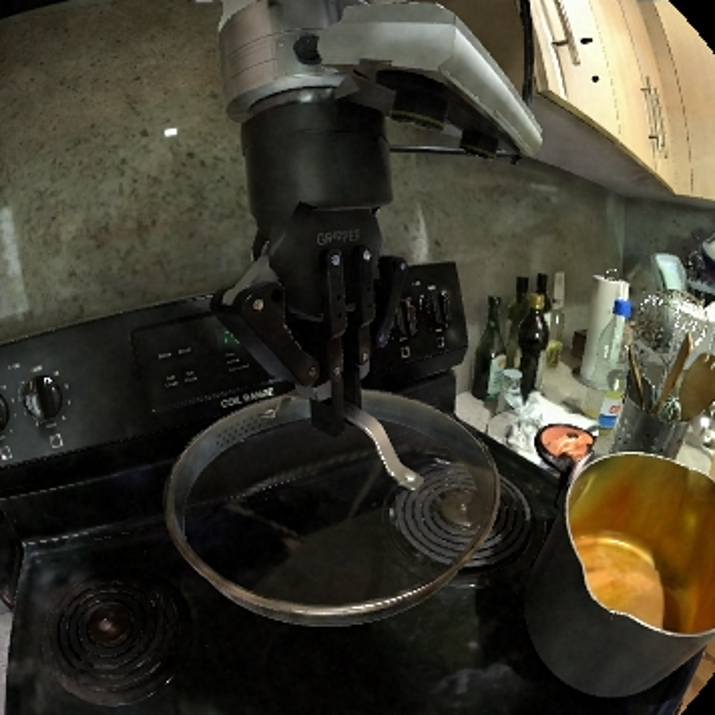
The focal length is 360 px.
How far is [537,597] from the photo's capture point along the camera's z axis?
25.3 centimetres

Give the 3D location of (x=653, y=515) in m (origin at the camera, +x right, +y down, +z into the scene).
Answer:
(0.367, 0.180, 0.303)

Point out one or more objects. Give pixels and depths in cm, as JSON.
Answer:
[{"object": "wall cabinet door", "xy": [641, 153], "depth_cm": 55.0}, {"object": "dark bottle", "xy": [481, 388], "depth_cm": 80.5}, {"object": "glass pot lid", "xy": [320, 509], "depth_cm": 17.4}]

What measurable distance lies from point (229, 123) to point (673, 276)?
4.632 ft

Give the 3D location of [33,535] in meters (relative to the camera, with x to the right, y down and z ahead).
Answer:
(-0.428, 0.248, 0.298)

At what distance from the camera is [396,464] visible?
0.659ft

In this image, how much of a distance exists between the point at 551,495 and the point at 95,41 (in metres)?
0.921

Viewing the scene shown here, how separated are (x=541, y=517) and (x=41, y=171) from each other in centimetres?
80.9

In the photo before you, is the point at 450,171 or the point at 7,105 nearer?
the point at 7,105

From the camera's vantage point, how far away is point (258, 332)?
0.141 meters

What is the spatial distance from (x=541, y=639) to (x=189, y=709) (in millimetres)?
318

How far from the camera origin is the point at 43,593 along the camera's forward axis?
24.6 cm

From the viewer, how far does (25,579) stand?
0.246 meters

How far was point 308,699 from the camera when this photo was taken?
0.694 ft

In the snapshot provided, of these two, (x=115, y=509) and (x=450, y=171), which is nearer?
(x=115, y=509)

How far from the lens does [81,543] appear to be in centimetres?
33.1

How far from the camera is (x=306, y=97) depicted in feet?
0.410
